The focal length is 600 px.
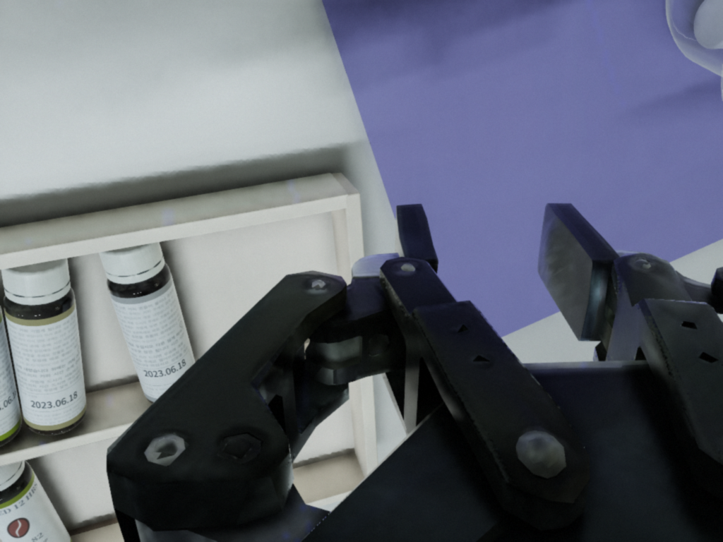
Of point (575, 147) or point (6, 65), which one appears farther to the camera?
point (575, 147)

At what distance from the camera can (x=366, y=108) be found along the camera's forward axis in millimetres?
234

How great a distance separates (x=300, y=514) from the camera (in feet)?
0.262

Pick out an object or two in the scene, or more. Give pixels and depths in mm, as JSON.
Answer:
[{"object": "white bottle", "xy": [43, 380], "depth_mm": 228}]

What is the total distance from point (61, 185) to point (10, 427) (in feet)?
0.334

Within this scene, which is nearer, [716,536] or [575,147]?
[716,536]

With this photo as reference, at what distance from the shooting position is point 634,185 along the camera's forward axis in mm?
294

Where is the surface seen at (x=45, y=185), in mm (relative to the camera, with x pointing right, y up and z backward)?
(-114, 31, -217)

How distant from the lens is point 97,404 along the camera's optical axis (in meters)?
0.262

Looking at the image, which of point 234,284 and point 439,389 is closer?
point 439,389

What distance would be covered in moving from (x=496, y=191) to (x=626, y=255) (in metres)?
0.149

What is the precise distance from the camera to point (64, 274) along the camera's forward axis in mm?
217

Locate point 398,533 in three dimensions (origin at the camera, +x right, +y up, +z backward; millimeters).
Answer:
(4, -31, -72)

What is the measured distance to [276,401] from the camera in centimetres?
10.3

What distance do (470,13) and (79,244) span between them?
0.164m

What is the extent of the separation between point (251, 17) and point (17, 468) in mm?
210

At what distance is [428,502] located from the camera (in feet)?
0.246

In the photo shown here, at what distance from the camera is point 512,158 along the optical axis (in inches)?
10.44
